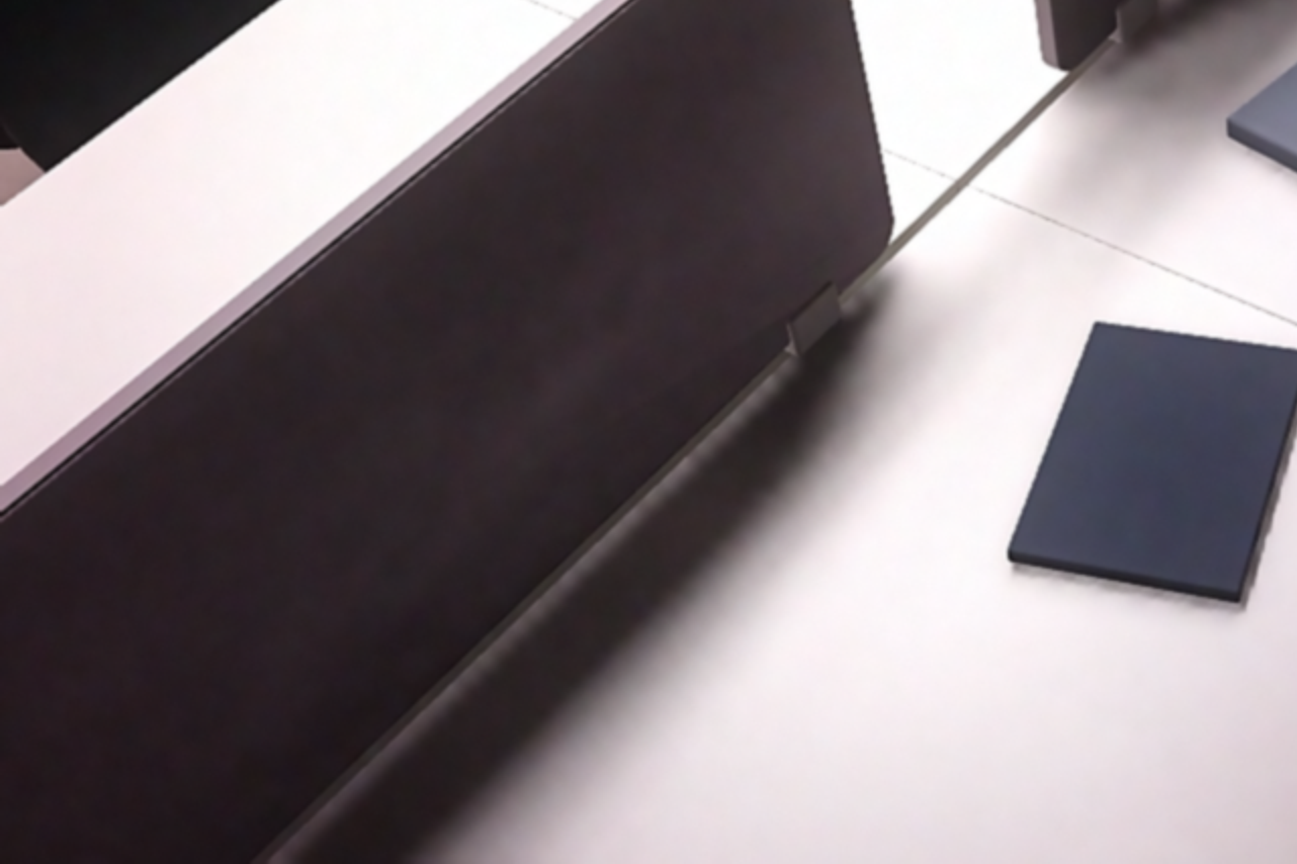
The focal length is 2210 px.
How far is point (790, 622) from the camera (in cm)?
141.8
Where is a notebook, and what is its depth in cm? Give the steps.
Location: (1103, 498)
Edges: (1054, 425), (1272, 489)
Apparent size = √((1272 - 1054)² + (489 - 425)²) = 227 px
Physical size ≈ 15.2 cm
Depth = focal length · physical size / apparent size = 2210 · 15.2 / 227 = 148.0 cm
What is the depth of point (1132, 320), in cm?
154.5
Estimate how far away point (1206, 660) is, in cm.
133.9
